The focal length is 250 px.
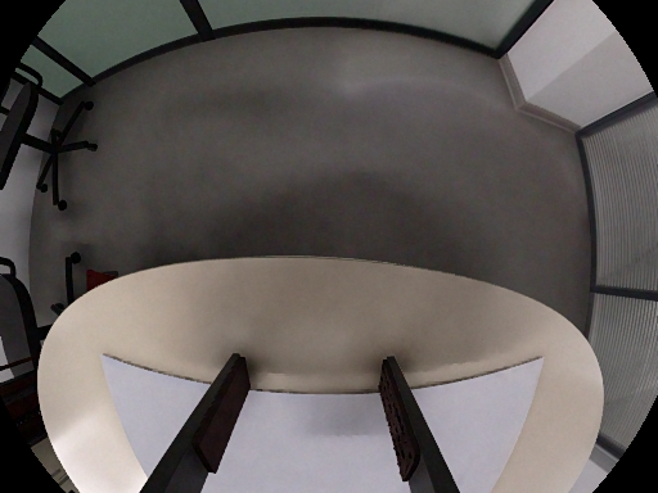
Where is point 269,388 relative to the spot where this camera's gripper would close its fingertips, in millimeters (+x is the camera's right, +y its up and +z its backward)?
(-22, -10, -2)

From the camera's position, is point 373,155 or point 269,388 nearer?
point 269,388

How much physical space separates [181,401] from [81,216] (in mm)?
1350

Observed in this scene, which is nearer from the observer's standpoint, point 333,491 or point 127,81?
point 333,491

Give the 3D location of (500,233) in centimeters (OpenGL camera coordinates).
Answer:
(66.2, 5.2, -80.1)

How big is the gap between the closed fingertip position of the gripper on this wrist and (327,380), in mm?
8

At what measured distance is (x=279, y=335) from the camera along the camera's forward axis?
0.108 metres

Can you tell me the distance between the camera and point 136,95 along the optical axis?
80.3 centimetres

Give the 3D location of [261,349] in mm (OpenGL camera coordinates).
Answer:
(-32, -49, -107)

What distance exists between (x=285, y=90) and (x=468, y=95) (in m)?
0.766

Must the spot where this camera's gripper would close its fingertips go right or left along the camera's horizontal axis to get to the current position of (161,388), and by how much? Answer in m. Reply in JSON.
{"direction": "left", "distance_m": 0.089}

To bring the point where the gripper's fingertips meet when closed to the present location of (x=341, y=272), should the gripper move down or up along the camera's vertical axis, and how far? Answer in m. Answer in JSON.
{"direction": "up", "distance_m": 0.049}

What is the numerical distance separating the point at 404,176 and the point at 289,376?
0.806m

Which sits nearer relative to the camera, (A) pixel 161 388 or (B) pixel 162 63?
(A) pixel 161 388

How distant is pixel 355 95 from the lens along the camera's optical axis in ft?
2.651

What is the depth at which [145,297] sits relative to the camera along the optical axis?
0.352 feet

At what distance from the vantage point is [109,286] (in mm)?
107

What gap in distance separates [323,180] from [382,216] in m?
0.227

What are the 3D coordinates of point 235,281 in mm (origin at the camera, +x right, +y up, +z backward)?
(-43, -16, -108)

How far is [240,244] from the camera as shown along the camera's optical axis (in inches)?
31.17

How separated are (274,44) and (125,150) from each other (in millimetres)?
816

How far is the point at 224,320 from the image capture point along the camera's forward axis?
0.353 feet

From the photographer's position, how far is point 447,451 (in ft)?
0.339

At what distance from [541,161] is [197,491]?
137.5cm

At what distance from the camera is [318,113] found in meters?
0.805
